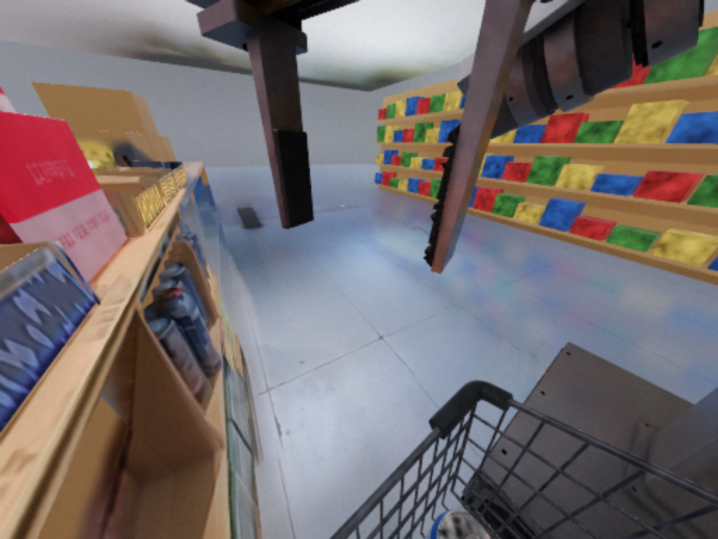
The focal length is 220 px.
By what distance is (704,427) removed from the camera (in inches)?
13.43

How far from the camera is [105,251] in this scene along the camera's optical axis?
11.94 inches

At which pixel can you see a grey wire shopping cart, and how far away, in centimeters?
(439, 423), 22.6 centimeters

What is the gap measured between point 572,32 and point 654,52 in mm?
59

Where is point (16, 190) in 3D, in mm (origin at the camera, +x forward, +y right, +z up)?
(198, -305, 70)

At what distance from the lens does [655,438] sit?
0.44 m

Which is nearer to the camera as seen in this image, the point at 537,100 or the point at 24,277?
the point at 24,277

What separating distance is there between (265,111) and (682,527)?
0.75 meters

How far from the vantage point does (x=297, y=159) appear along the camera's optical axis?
0.12 meters

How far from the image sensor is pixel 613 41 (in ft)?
0.56

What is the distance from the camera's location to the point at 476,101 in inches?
2.37

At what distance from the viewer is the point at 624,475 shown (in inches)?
15.97

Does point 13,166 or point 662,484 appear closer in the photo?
point 13,166

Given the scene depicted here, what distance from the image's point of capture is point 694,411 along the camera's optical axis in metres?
0.38

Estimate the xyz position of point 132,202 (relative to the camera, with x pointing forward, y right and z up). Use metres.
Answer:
(0.373, -0.380, 0.112)

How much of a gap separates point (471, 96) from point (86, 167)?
1.597 feet

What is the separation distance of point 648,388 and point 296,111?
95.1cm
